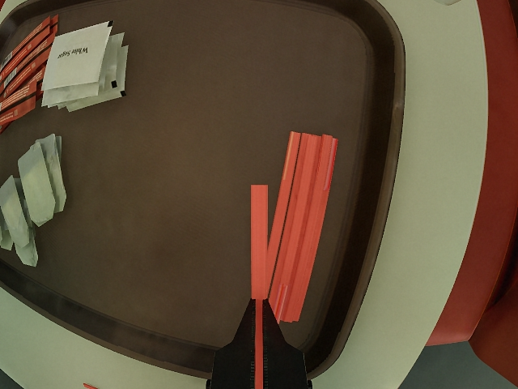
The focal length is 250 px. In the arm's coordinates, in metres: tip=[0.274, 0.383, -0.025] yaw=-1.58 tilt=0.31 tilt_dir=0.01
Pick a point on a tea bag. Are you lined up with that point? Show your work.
Tea bag: pixel (27, 173)
Where the gripper would land: (259, 257)
Offset right in the image: about -0.187 m
Offset up in the image: about 0.060 m
Image right, in the arm's axes = (cos(yaw), sin(yaw)) = (cos(-1.58), sin(-1.58)) = (-0.009, -1.000)
Image up, in the arm's axes = (-sin(yaw), cos(yaw)) = (1.000, -0.009)
Move = offset right * image right + offset up * image up = -0.187 * (-0.009, -1.000) + 0.060 * (1.000, -0.009) = (0.062, 0.186) m
New position = tip + move = (0.274, 0.383) + (0.062, 0.186) = (0.336, 0.569) m
Length of the move = sqrt(0.062^2 + 0.186^2) = 0.196 m
Lined up (within 0.02 m)? 0.196 >= 0.02, so no
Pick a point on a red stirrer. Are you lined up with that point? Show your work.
Red stirrer: pixel (299, 216)
Where the gripper would land: (259, 257)
Offset right in the image: about 0.024 m
Offset up in the image: about 0.028 m
Image right, in the arm's axes = (cos(yaw), sin(yaw)) = (cos(-1.58), sin(-1.58)) = (-0.009, -1.000)
Image up, in the arm's axes = (-sin(yaw), cos(yaw)) = (1.000, -0.009)
Move = offset right * image right + offset up * image up = 0.024 * (-0.009, -1.000) + 0.028 * (1.000, -0.009) = (0.028, -0.024) m
New position = tip + move = (0.274, 0.383) + (0.028, -0.024) = (0.302, 0.359) m
Length of the move = sqrt(0.028^2 + (-0.024)^2) = 0.037 m
Lined up (within 0.02 m)? 0.037 >= 0.02, so no
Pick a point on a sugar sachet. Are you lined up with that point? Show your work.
Sugar sachet: pixel (75, 52)
Where the gripper would land: (259, 257)
Offset right in the image: about -0.119 m
Offset up in the image: about 0.137 m
Image right, in the arm's axes = (cos(yaw), sin(yaw)) = (cos(-1.58), sin(-1.58)) = (-0.009, -1.000)
Image up, in the arm's axes = (-sin(yaw), cos(yaw)) = (1.000, -0.009)
Move = offset right * image right + offset up * image up = -0.119 * (-0.009, -1.000) + 0.137 * (1.000, -0.009) = (0.138, 0.118) m
New position = tip + move = (0.274, 0.383) + (0.138, 0.118) = (0.412, 0.501) m
Length of the move = sqrt(0.138^2 + 0.118^2) = 0.182 m
Lined up (within 0.02 m)? 0.182 >= 0.02, so no
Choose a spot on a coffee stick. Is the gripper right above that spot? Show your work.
Coffee stick: pixel (23, 102)
Where the gripper would land: (259, 257)
Offset right in the image: about -0.201 m
Offset up in the image: about 0.121 m
Image right, in the arm's axes = (cos(yaw), sin(yaw)) = (cos(-1.58), sin(-1.58)) = (-0.009, -1.000)
Image up, in the arm's axes = (-sin(yaw), cos(yaw)) = (1.000, -0.009)
Move = offset right * image right + offset up * image up = -0.201 * (-0.009, -1.000) + 0.121 * (1.000, -0.009) = (0.123, 0.200) m
New position = tip + move = (0.274, 0.383) + (0.123, 0.200) = (0.397, 0.583) m
Length of the move = sqrt(0.123^2 + 0.200^2) = 0.235 m
Lined up (within 0.02 m)? 0.235 >= 0.02, so no
